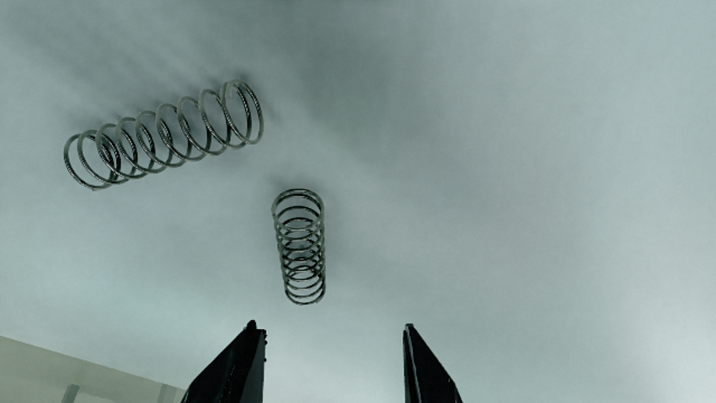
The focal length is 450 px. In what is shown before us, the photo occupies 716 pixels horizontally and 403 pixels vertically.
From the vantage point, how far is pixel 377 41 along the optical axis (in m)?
0.10

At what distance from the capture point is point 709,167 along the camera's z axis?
0.425 feet

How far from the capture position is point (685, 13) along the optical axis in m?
0.09

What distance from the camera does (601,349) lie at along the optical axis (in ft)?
0.77

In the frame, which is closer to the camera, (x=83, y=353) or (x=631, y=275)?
(x=631, y=275)

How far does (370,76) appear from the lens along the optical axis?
0.11 meters

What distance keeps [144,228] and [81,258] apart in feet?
0.12

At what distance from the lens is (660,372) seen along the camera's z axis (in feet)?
0.85

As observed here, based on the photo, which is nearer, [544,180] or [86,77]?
[86,77]

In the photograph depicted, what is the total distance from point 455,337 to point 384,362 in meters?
0.05

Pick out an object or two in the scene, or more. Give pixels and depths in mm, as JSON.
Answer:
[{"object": "metal coil spring", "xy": [304, 228], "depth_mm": 129}]

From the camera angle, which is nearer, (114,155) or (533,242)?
(114,155)

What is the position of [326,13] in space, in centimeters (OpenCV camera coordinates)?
(-0.7, -4.0, 9.6)

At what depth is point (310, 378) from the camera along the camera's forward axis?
280 mm

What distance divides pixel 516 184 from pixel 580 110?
3.0 centimetres

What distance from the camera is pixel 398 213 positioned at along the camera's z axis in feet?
0.49

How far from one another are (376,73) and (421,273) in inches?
3.75

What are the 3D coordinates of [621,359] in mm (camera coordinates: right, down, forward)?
(145, 87, 246)
